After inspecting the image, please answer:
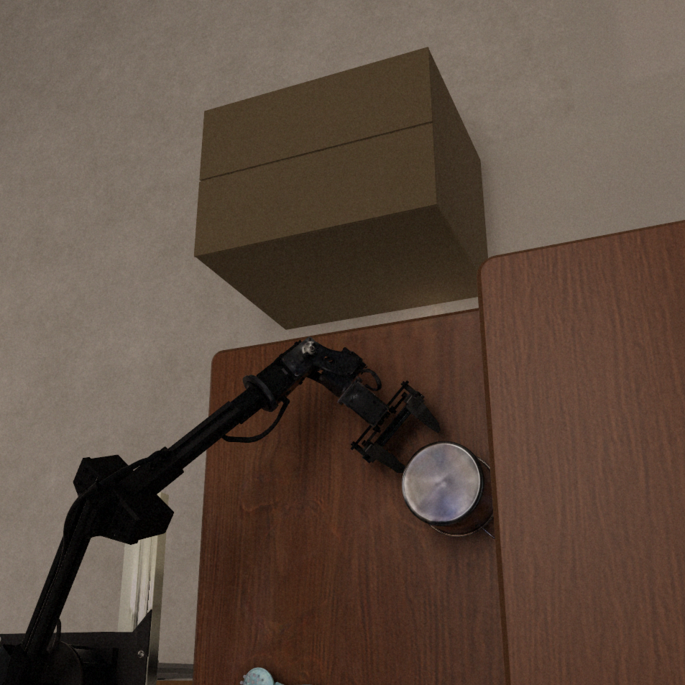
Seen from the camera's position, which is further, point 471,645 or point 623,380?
point 471,645

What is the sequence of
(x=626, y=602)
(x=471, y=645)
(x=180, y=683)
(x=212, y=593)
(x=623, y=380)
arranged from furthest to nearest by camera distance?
(x=180, y=683)
(x=212, y=593)
(x=471, y=645)
(x=623, y=380)
(x=626, y=602)

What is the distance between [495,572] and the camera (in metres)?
0.909

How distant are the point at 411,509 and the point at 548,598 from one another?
18.8cm

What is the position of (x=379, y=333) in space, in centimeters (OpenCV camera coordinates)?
(4.7, -1.2, 106.7)

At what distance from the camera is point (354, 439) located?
102.9 cm

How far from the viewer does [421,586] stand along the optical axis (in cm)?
93.5

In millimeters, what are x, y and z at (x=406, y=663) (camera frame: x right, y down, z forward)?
(69, 348, 912)

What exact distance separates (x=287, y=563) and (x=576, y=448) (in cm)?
39.3

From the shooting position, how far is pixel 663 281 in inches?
32.20

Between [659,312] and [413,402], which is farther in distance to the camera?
[413,402]

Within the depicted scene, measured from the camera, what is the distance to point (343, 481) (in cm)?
101.5

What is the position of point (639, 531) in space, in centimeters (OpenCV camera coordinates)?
(26.3, 16.8, 74.8)

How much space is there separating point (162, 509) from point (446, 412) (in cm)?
34.8

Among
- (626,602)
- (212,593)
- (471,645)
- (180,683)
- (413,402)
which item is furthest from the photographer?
(180,683)

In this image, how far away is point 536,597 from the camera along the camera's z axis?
762mm

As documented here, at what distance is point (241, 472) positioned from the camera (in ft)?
3.527

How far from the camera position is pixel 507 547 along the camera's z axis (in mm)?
787

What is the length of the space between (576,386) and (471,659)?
1.029ft

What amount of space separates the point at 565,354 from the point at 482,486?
0.538ft

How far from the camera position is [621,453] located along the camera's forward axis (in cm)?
77.7

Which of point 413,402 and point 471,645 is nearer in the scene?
point 471,645

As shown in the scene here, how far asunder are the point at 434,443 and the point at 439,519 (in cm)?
8.2
